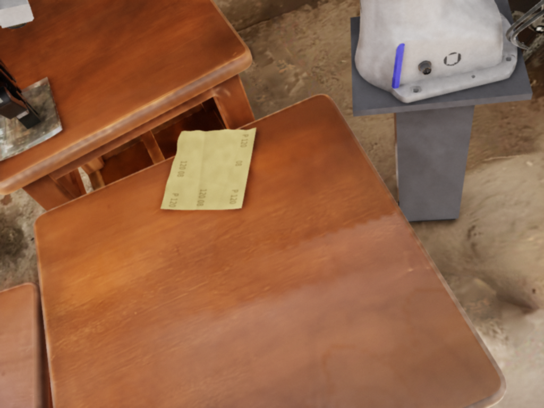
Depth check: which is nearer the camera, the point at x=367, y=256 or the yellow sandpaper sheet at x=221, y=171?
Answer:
point at x=367, y=256
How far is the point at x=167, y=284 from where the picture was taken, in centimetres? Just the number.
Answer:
58.0
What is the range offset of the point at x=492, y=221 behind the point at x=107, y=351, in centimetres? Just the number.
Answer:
50.6
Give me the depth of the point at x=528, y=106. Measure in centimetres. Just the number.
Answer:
118.4
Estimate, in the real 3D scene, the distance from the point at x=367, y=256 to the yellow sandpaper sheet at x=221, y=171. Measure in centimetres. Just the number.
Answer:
20.7
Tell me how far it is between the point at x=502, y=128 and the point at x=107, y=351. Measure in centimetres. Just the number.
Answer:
96.5
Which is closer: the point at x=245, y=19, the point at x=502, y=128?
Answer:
point at x=502, y=128
